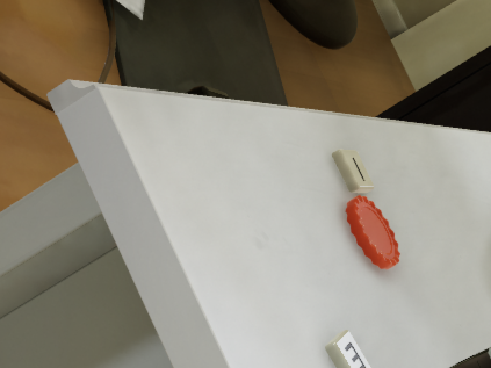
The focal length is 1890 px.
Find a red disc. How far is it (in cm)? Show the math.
Position in the image: (376, 226)
Opposite edges: (355, 197), (390, 267)
Span in pixels = √((390 - 355)² + (267 - 197)²) = 78 px
Real span ≈ 3.2 cm
Depth = focal length × real span / span in pixels = 1890 × 3.2 / 78 = 77.5 cm
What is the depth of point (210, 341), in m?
0.617
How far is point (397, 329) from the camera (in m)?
0.754
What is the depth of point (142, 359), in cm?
68.4
